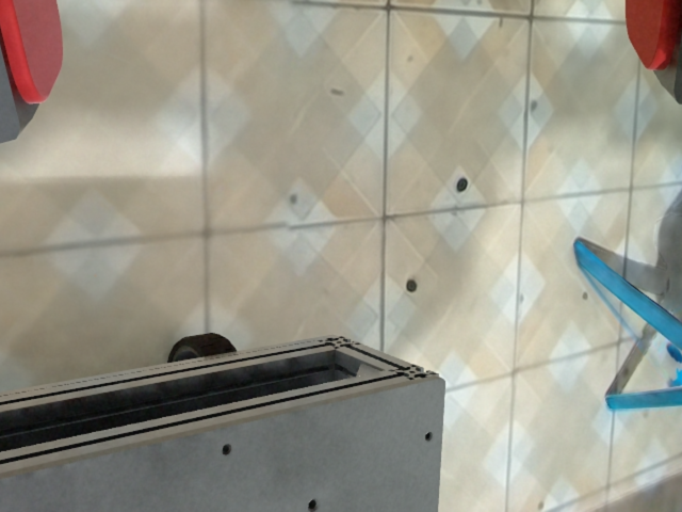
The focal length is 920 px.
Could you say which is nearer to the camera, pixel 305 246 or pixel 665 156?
pixel 305 246

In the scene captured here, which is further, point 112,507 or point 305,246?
point 305,246

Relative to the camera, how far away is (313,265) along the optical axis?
1.314 meters

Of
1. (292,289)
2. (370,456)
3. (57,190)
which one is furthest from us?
(292,289)

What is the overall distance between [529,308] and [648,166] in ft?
1.320

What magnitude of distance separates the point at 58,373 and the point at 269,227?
1.100 feet

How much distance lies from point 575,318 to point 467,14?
61.3 centimetres

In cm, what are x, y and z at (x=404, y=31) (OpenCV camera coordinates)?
(9.3, -32.8, 134.7)

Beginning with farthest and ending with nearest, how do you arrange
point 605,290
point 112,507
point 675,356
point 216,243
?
1. point 675,356
2. point 605,290
3. point 216,243
4. point 112,507

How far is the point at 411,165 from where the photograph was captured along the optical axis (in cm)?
139.6

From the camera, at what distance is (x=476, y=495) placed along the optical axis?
1612mm

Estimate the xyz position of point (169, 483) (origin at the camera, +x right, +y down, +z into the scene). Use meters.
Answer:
(-0.141, 0.187, 0.760)

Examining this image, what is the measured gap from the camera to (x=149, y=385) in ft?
2.909

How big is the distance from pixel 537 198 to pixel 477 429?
0.410m

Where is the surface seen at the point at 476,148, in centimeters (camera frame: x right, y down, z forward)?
(21.8, -17.2, 147.4)

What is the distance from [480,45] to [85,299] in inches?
28.68

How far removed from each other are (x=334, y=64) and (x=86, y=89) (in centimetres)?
35.9

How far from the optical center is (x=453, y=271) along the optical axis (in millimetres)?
1484

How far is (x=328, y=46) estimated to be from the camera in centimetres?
127.1

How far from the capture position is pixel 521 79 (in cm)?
151.3

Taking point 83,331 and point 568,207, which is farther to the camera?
point 568,207

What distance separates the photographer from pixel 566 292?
1670mm

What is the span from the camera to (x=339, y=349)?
1.020 m
